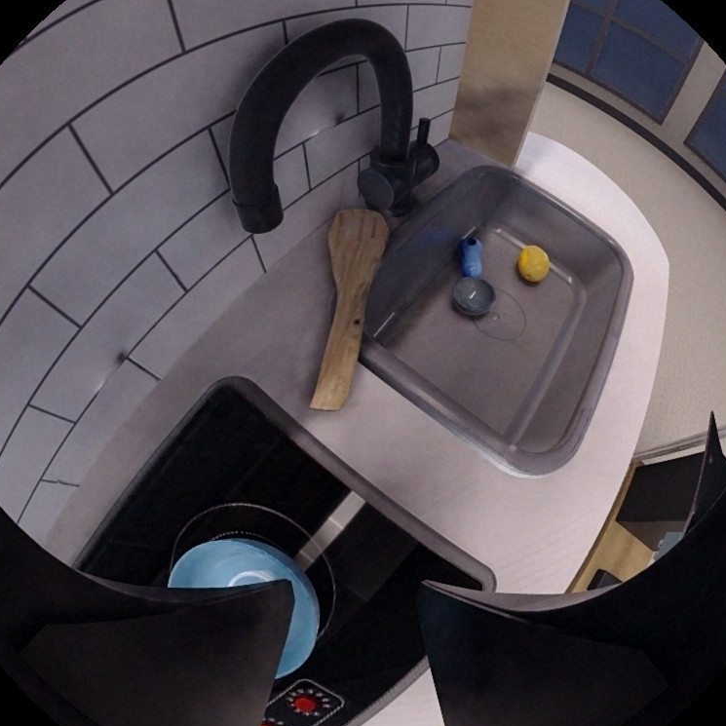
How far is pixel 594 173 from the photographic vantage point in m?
0.267

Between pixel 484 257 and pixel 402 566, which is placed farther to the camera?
pixel 484 257

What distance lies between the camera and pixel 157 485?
5.82 inches

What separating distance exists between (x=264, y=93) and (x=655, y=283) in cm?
33.0

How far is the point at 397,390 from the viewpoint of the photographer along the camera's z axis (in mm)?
172

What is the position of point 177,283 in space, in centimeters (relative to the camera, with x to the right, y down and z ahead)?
(-9.6, -4.1, 14.6)

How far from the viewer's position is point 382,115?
0.156 m

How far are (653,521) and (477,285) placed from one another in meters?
0.680

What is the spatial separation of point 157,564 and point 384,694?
0.141 m

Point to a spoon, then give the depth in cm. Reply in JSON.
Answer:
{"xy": [467, 289], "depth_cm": 26.0}

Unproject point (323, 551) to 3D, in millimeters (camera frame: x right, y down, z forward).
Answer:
(-19, 91, 138)

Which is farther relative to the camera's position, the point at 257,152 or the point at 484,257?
the point at 484,257

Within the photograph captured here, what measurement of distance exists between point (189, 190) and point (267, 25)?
0.084 m

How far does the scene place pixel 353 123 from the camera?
16.6cm

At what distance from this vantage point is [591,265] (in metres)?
0.246

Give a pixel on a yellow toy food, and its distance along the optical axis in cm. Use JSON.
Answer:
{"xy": [540, 265], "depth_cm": 24.5}

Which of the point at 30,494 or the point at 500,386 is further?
the point at 500,386

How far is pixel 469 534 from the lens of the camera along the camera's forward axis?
0.471 ft

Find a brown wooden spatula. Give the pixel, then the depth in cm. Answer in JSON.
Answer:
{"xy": [364, 241], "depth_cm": 20.2}

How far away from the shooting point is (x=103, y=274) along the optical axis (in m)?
0.104

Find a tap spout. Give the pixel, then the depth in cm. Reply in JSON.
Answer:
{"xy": [251, 210], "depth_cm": 12.6}
